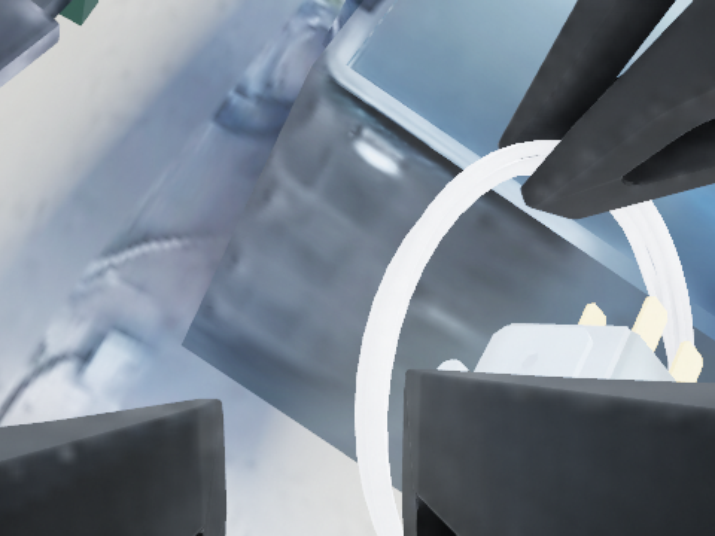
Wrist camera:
Input: How far from the camera would you say pixel x=630, y=322 is (centimeters)?
Output: about 65.8 cm
Input: For pixel x=139, y=420 and pixel x=367, y=124, which is farther from the camera?
Output: pixel x=367, y=124
Input: Please report the distance between the lens and pixel x=443, y=58. I need it in centimeters.
Output: about 66.6 cm
Input: How far does the camera sit from pixel x=331, y=438 (centimeters)?
Output: about 109.0 cm
Input: Distance, pixel x=367, y=124 to pixel x=587, y=179 (centimeters)?
Output: about 48.7 cm
